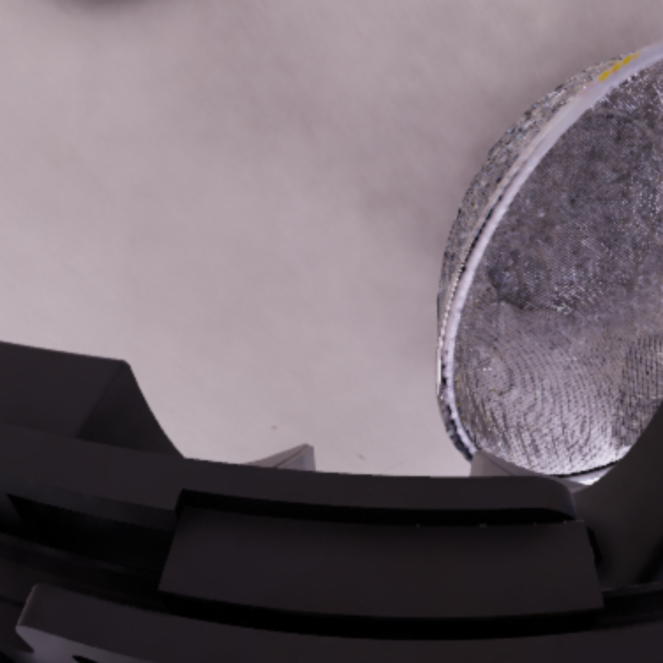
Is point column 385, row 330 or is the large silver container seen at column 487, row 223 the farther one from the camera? Point column 385, row 330 is further away.
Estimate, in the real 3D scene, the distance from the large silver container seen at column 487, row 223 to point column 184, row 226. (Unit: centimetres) Close to 12.4 centimeters.
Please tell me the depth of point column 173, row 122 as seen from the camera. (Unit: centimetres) About 20.7 centimeters.
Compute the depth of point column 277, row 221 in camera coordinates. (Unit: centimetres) The depth is 24.1 centimeters.
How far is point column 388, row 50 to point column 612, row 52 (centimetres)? About 11.0 centimeters.
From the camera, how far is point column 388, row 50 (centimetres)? 20.8 centimeters or so.
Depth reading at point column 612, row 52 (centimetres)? It's about 22.7 centimeters away.
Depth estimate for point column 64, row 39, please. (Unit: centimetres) About 17.9 centimeters from the camera.
